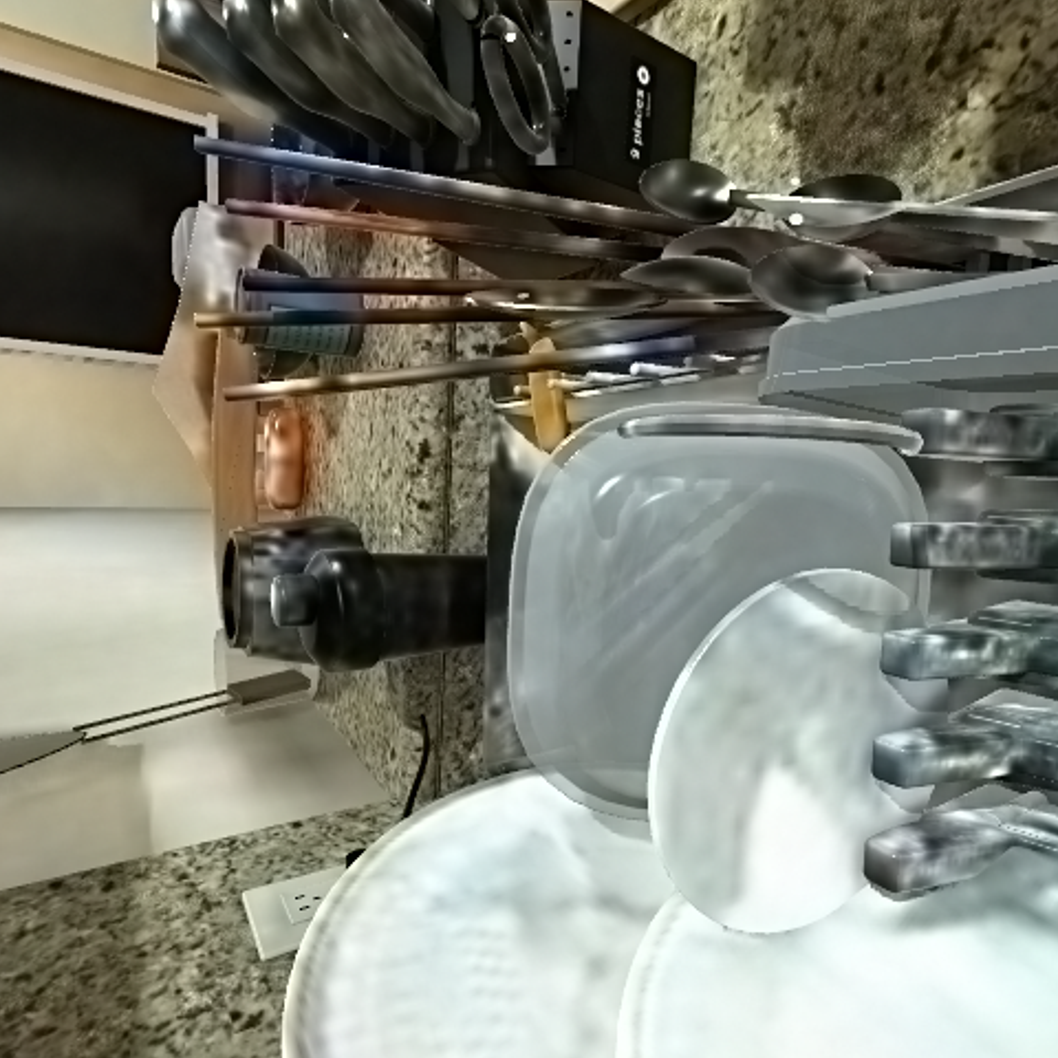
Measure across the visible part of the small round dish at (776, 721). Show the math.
Actual size ≈ 12.8 cm
Edge pixels: (683, 895), (910, 599)
Apparent size = √((910 - 683)² + (895 - 599)²) = 373 px
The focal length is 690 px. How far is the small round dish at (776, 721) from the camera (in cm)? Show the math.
Distance = focal length × actual size / apparent size = 690 × 12.8 / 373 = 23.7 cm
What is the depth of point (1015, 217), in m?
0.205
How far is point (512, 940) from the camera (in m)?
0.298
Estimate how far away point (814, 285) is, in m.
0.205
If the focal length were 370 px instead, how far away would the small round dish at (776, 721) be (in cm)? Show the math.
Distance = focal length × actual size / apparent size = 370 × 12.8 / 373 = 12.7 cm
